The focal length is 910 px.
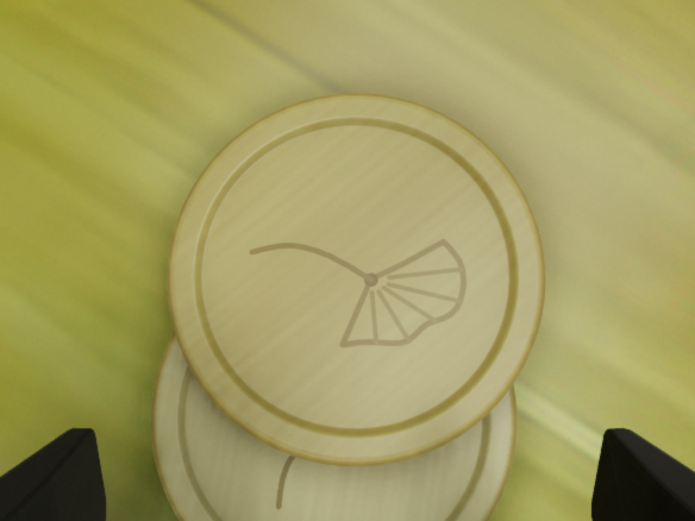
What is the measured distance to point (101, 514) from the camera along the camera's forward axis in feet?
0.378

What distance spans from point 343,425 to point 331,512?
0.073 feet

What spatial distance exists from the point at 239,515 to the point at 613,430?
101 mm

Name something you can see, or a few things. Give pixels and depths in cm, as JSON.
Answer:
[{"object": "tan wooden coaster", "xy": [335, 315], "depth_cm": 18.3}]

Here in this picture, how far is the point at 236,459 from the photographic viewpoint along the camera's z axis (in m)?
0.190

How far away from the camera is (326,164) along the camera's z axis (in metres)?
0.189

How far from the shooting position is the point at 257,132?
0.189 m

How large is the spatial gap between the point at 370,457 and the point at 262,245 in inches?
1.88

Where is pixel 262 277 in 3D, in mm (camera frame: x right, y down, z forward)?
(-17, 4, 185)

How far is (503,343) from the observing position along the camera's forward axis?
0.591ft

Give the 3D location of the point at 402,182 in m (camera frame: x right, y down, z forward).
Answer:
(0.011, -0.016, 0.188)

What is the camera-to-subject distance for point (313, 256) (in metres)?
0.185

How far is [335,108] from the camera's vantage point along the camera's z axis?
7.47 inches

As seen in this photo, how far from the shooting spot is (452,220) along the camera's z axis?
18.6 centimetres
